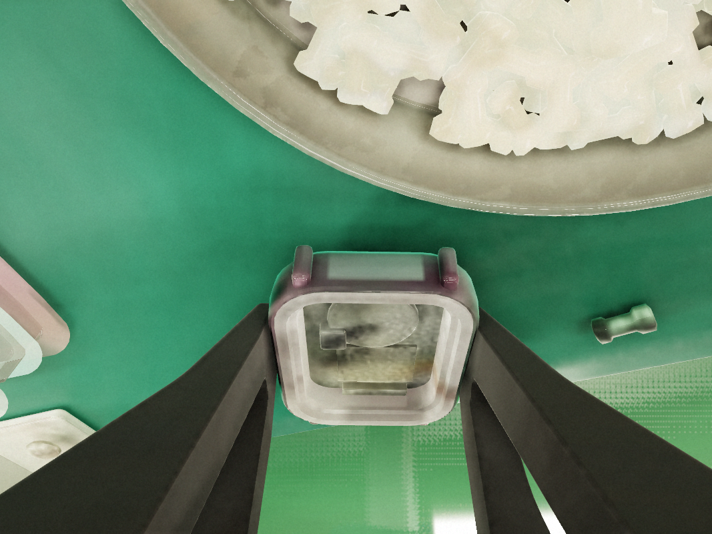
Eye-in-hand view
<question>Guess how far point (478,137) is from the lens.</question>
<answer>about 3.1 inches</answer>
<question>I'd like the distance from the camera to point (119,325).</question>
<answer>about 5.1 inches</answer>
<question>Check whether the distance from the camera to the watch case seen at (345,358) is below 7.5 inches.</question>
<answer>yes</answer>
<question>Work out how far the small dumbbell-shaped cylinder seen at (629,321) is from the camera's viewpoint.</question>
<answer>about 4.8 inches</answer>
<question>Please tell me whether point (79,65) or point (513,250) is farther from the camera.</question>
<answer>point (513,250)</answer>
